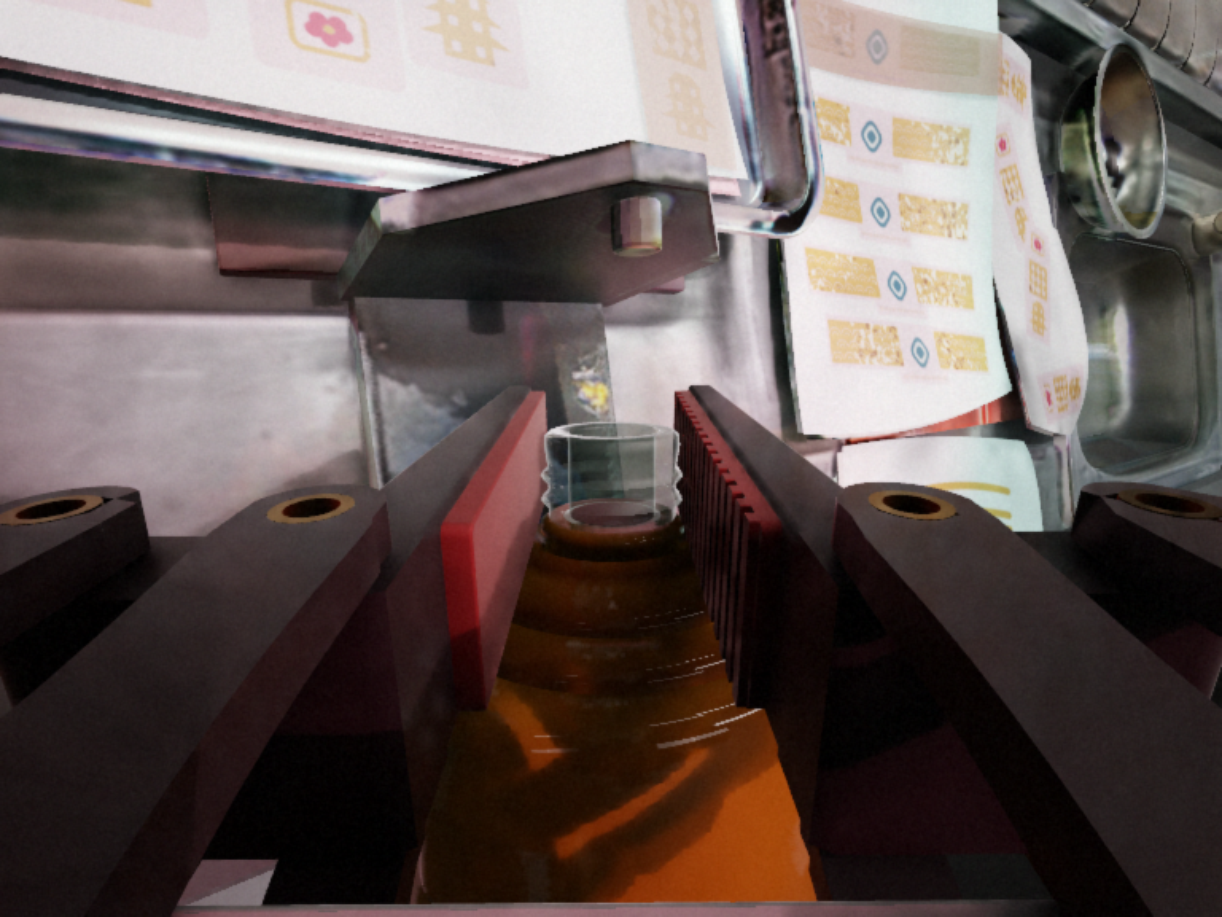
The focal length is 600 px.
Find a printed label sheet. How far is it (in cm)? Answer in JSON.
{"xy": [915, 161], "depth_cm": 40.1}
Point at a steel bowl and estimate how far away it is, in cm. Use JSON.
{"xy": [1117, 139], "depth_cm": 57.8}
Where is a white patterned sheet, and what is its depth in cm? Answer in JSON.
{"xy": [945, 61], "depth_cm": 39.7}
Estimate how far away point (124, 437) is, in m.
0.19
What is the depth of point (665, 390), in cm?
30.4
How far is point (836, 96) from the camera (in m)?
0.36
